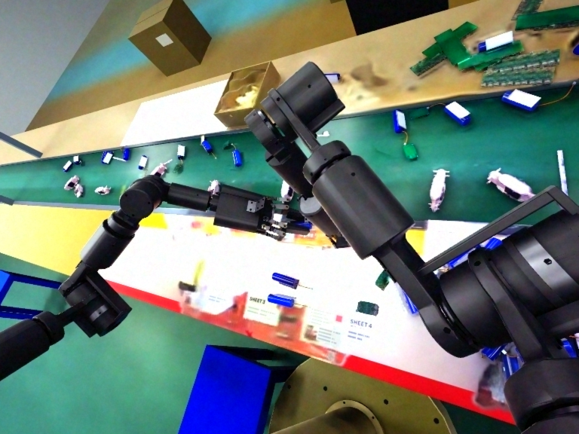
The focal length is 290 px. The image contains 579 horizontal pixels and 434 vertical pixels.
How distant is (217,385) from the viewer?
1012mm

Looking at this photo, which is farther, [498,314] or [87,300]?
[87,300]

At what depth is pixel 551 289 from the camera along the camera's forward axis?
0.20 metres

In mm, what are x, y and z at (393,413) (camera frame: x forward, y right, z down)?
(819, 295, 554)

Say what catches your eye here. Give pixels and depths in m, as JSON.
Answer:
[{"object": "green circuit board", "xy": [527, 61], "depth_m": 0.640}, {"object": "toy", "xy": [436, 195], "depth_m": 0.589}, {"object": "blue battery pack", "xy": [399, 117], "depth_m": 0.721}]

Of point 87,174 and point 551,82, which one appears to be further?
point 87,174

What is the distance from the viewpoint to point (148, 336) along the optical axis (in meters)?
1.86

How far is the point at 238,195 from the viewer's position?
0.64 meters

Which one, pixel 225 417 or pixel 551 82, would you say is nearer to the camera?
pixel 551 82

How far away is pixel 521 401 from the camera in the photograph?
16.3 centimetres

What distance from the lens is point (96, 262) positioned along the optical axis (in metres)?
0.59

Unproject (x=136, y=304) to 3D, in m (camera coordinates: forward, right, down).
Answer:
(2.042, -1.075, 0.613)

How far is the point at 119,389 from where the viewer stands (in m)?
1.80

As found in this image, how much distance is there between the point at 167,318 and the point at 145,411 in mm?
503

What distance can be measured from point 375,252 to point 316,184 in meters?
0.09

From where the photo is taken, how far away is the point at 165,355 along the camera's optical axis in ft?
5.70

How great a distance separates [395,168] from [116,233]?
2.064 ft

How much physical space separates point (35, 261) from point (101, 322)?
1.15 m
